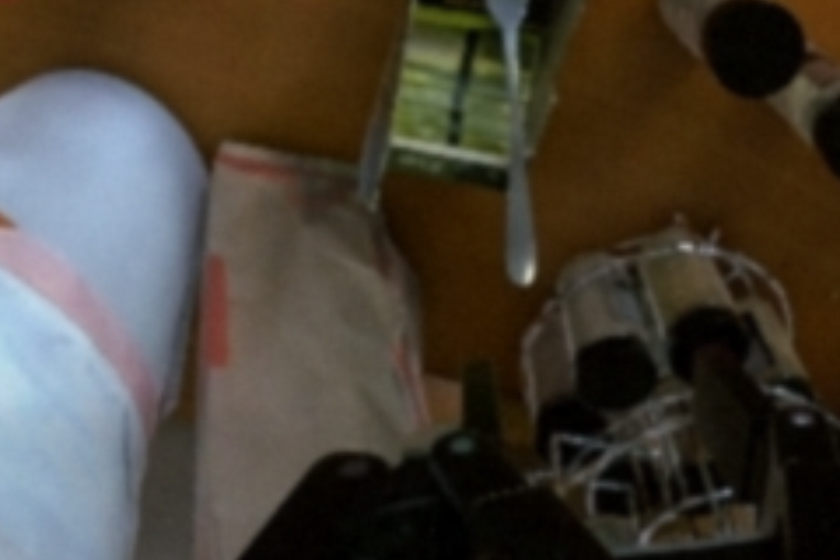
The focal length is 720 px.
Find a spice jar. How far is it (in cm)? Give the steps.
Pixel: (610, 365)
Edge pixels: (570, 355), (643, 330)
Span in pixels = √((643 − 570)² + (355 − 330)²) = 77 px
Real span ≈ 4.0 cm
Depth = focal length × real span / span in pixels = 720 × 4.0 / 77 = 37.4 cm
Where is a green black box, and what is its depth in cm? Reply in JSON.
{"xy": [428, 85], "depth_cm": 32.8}
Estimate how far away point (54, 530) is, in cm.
19.4
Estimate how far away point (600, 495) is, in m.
0.42
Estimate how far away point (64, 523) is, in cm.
19.9
